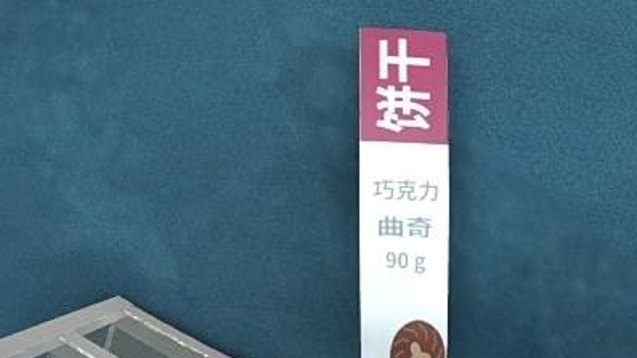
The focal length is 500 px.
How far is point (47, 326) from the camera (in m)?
0.206
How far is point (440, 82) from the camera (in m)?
0.223
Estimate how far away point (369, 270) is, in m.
0.229
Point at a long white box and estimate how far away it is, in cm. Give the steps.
Position in the image: (393, 143)
Endpoints: (359, 273), (447, 273)
Apparent span = 447 - 359 = 88 px
Actual span: about 4.1 cm
Depth = focal length * actual span / apparent span = 500 * 4.1 / 88 = 23.3 cm
